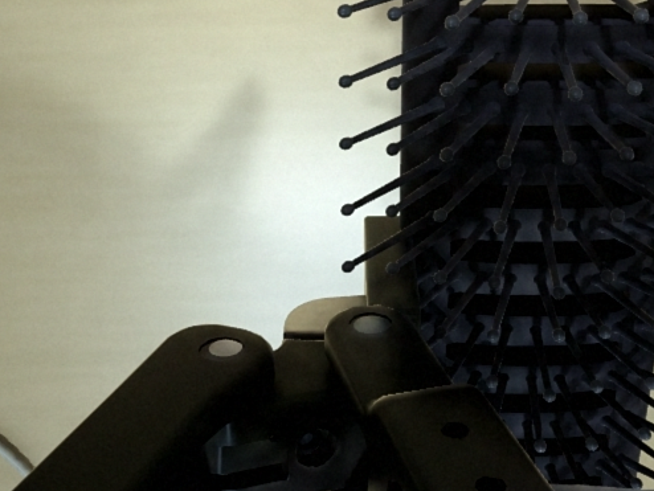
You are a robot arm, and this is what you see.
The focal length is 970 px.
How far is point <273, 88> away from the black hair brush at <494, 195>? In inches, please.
About 4 inches.
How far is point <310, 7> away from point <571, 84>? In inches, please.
About 4 inches.
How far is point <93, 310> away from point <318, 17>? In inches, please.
About 4 inches.
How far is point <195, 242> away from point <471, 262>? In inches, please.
About 4 inches.
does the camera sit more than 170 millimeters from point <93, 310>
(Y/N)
Y
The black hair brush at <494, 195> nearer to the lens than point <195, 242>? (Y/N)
Y
